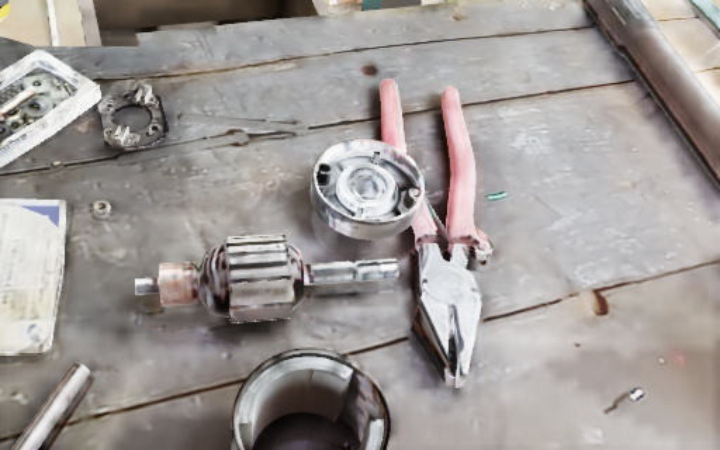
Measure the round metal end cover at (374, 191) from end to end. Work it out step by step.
Actual size ≈ 5.6 cm
Edges: (312, 175), (420, 203)
Size in pixels = sqrt((420 - 312)^2 + (203 - 175)^2) = 112 px
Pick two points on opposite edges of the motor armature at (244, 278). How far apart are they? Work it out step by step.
Actual size ≈ 12.0 cm
Edges: (135, 285), (397, 270)
Size in pixels = sqrt((397 - 135)^2 + (285 - 270)^2) = 262 px
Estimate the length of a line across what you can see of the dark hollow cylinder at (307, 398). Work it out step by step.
Actual size ≈ 5.7 cm
Edges: (235, 398), (386, 398)
Size in pixels = 386 - 235 = 151 px
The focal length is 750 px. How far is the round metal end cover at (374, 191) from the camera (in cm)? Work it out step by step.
Depth = focal length * actual size / size in pixels = 750 * 5.6 / 112 = 37.5 cm
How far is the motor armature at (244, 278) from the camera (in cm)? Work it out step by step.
Depth = focal length * actual size / size in pixels = 750 * 12.0 / 262 = 34.4 cm
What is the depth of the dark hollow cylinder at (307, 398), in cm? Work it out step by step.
Depth = focal length * actual size / size in pixels = 750 * 5.7 / 151 = 28.3 cm
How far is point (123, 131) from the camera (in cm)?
40.8
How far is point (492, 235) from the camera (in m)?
0.410
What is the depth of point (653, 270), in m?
0.410
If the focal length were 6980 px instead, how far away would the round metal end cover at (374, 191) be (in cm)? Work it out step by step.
Depth = focal length * actual size / size in pixels = 6980 * 5.6 / 112 = 349.0 cm
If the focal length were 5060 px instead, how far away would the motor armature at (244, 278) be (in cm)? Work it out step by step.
Depth = focal length * actual size / size in pixels = 5060 * 12.0 / 262 = 231.8 cm
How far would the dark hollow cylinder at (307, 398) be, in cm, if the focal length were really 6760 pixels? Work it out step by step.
Depth = focal length * actual size / size in pixels = 6760 * 5.7 / 151 = 255.2 cm
